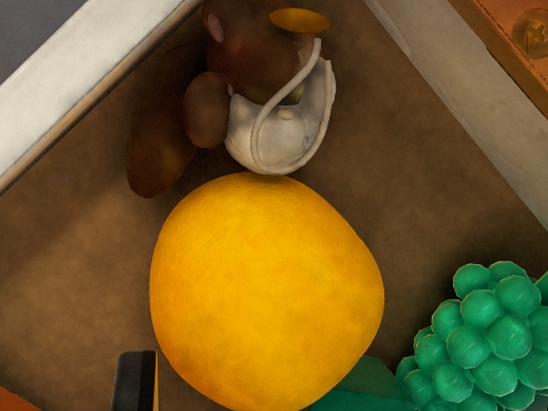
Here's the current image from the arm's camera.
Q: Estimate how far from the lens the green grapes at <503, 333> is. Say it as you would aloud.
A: Twenty-three centimetres.
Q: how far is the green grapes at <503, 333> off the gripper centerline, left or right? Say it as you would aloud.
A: Six centimetres right.
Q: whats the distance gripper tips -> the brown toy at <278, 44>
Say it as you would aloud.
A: Eight centimetres.
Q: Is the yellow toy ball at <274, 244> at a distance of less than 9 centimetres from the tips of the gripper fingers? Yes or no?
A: Yes.
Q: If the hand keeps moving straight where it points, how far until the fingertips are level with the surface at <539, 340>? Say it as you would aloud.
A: Six centimetres.
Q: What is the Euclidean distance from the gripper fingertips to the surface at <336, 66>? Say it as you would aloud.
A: Ten centimetres.
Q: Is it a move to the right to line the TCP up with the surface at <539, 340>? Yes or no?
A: Yes.
